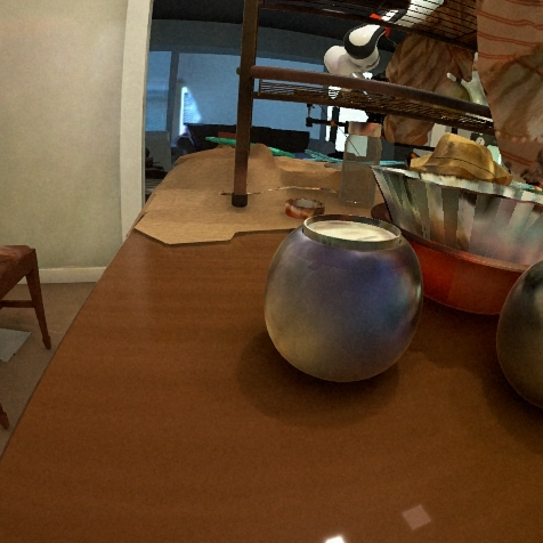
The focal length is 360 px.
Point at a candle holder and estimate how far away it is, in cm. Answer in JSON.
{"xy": [350, 316], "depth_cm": 11.3}
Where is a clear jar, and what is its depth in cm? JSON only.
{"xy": [363, 142], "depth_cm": 39.6}
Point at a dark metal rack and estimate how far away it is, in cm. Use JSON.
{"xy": [251, 15], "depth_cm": 31.2}
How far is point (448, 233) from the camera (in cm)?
17.1
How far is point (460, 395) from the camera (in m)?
0.12
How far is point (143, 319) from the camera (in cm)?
17.0
